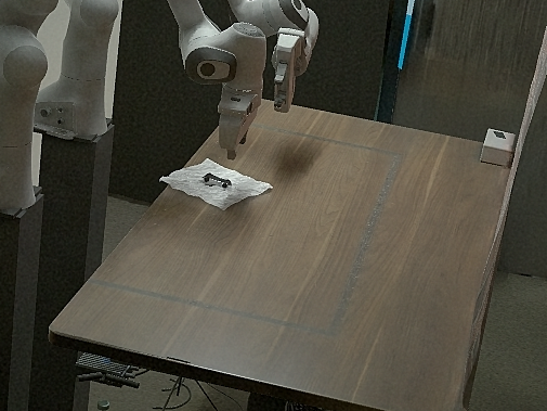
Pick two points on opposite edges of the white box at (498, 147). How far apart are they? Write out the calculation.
Physical size ≈ 7.4 cm
Edges: (483, 144), (512, 151)
Size in the image = √((512 − 483)² + (151 − 144)²) = 30 px
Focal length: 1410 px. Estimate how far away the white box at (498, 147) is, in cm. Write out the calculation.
Depth = focal length × physical size / size in the image = 1410 × 7.4 / 30 = 347.8 cm
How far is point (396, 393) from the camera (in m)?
2.471
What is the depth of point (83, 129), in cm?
343.6
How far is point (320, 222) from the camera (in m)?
3.124
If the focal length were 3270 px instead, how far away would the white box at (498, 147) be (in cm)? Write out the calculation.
Depth = focal length × physical size / size in the image = 3270 × 7.4 / 30 = 806.6 cm
